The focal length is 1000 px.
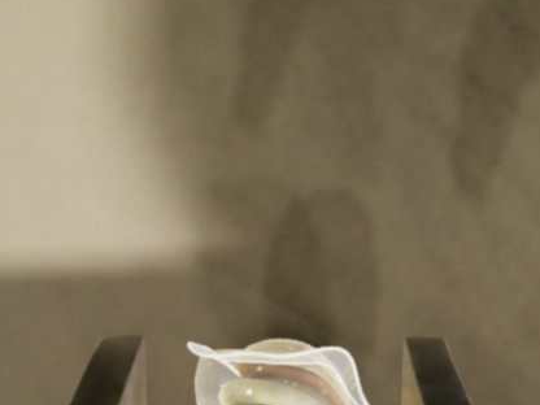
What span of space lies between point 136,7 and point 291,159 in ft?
0.18

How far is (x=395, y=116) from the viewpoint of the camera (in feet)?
0.72

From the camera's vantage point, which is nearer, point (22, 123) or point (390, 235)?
point (390, 235)

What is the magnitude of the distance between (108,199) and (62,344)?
0.115 feet

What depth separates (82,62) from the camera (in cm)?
24.3

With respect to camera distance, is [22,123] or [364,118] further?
[22,123]

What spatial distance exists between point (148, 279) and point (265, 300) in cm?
2.8

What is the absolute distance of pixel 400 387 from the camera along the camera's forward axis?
20.9 centimetres

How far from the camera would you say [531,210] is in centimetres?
20.8

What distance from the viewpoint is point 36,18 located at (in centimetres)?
24.9

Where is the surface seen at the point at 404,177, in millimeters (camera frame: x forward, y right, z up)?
(217, 29, 6)

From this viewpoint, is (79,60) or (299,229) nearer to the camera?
(299,229)

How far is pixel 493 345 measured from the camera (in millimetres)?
206

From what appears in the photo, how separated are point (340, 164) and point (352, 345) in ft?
0.13

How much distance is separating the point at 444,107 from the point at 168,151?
6.4 cm

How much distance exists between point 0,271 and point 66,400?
0.115 ft

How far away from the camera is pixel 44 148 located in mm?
242

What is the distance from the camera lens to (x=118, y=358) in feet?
0.52

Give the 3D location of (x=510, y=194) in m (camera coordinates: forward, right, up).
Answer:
(0.210, 0.051, 0.002)

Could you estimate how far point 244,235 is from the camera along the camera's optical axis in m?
0.22

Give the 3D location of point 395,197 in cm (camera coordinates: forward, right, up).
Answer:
(21.7, 2.7, 0.1)
